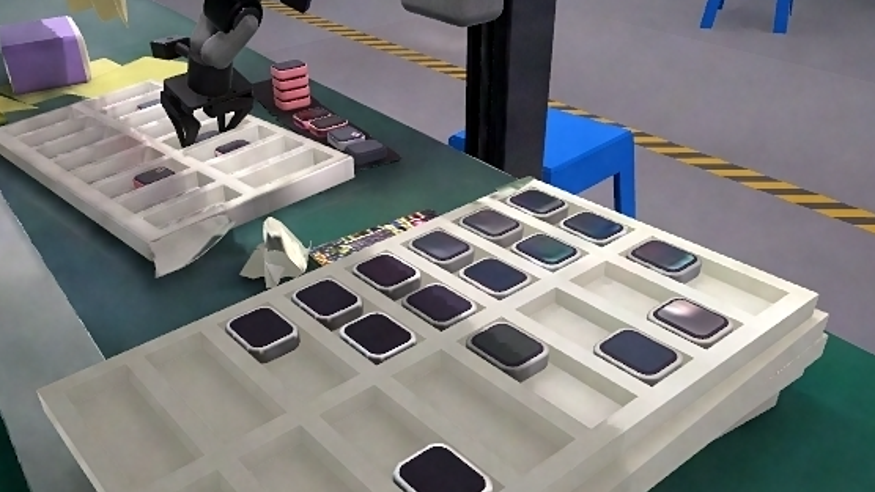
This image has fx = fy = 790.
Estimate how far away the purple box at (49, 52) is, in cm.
129.4
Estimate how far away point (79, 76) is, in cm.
139.1
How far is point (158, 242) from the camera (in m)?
0.848
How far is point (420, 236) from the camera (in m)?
0.667
